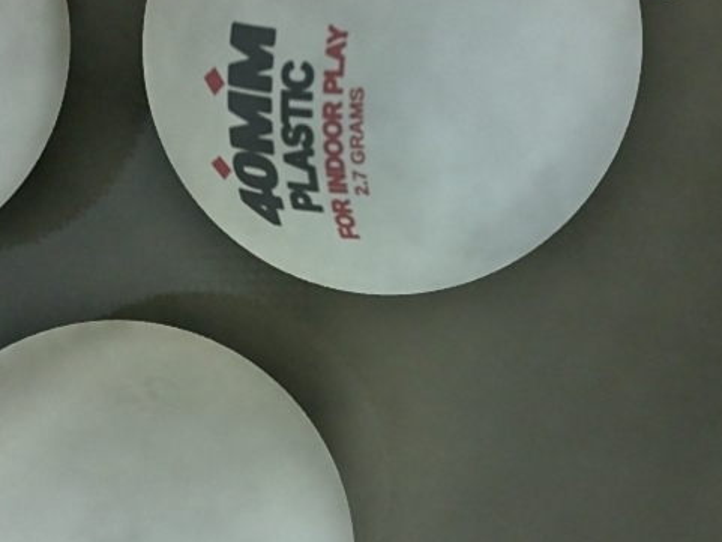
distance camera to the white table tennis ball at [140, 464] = 15 centimetres
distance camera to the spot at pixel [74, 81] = 19 centimetres
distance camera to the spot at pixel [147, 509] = 15 centimetres
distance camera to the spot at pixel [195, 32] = 15 centimetres
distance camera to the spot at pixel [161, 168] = 19 centimetres
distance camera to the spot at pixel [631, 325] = 18 centimetres
